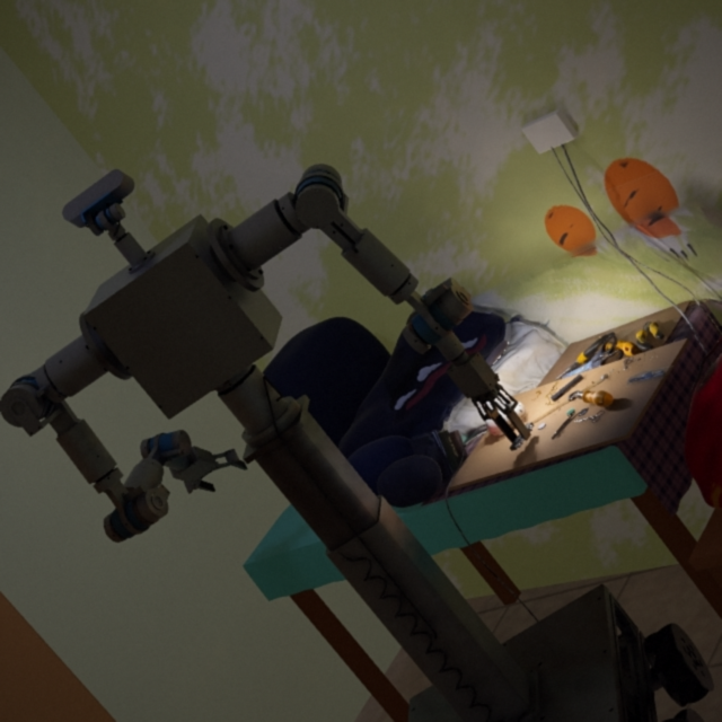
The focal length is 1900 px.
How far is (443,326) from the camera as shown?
375.0 centimetres

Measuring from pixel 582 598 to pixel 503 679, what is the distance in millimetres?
394

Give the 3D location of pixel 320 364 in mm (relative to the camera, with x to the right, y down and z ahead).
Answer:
(-101, 10, 4790)

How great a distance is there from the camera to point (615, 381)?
4.180 meters

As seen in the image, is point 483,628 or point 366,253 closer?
point 366,253

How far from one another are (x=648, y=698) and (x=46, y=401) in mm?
1443

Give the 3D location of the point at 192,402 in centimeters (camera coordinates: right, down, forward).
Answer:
(-34.0, 8.3, 382.5)

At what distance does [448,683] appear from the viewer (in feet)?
13.323

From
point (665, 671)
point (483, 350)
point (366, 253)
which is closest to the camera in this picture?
point (366, 253)

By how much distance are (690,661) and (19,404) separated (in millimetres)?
1595

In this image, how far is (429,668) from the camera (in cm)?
405.0

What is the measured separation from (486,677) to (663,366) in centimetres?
76.8

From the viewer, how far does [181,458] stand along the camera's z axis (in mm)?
4400

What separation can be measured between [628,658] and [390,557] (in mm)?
692

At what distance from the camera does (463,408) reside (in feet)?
14.816

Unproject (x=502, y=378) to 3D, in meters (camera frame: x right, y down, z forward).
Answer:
(0.338, 0.042, 4.520)

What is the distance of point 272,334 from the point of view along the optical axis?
150.18 inches

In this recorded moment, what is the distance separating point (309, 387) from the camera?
15.587ft

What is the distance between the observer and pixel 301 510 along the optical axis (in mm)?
3936

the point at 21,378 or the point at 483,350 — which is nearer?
the point at 21,378

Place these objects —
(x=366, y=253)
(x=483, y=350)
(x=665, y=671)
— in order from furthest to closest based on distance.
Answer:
(x=483, y=350) → (x=665, y=671) → (x=366, y=253)

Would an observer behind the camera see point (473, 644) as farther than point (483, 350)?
No

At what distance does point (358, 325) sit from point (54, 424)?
115.4 cm
